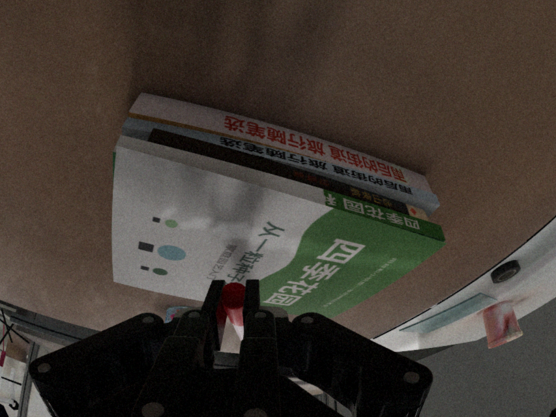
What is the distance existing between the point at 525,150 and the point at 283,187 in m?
0.25

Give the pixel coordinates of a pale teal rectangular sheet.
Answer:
(456, 310)

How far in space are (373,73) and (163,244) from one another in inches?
7.04

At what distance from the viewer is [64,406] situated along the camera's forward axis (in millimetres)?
61

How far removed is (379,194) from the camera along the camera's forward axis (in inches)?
7.99

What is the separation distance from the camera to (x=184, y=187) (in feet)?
0.49

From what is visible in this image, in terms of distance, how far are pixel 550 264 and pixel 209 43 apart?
0.75 meters

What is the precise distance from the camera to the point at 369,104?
0.18 m

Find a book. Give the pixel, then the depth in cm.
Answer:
(137, 131), 15.3 cm

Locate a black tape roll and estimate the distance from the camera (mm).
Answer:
(504,272), 403 mm

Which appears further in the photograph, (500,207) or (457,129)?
(500,207)

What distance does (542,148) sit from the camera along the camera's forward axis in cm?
21.1

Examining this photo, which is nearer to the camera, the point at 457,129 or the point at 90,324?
the point at 457,129

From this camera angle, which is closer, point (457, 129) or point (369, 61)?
point (369, 61)

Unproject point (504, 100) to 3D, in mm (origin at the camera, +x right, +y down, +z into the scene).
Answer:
(180, -83, 175)

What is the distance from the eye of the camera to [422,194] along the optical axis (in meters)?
0.21

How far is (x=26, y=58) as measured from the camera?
0.433 ft

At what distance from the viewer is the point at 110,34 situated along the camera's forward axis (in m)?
0.14

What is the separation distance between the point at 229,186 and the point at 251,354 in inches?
3.58

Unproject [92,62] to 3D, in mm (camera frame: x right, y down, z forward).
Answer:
(-117, -94, 147)
